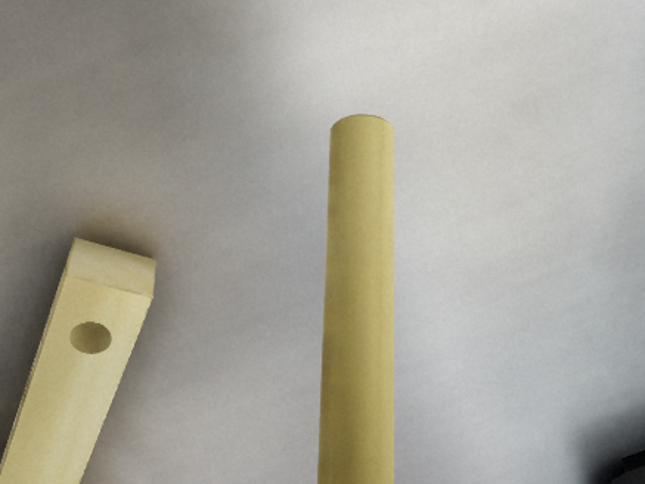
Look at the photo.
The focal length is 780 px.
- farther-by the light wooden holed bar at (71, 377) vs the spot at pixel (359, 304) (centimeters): 6.6
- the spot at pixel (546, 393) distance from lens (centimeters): 20.2
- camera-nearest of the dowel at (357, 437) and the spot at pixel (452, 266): dowel at (357, 437)
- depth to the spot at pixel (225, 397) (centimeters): 19.0
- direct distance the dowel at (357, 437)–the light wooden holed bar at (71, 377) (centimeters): 9.1
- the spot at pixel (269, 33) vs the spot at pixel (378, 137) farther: spot at pixel (269, 33)
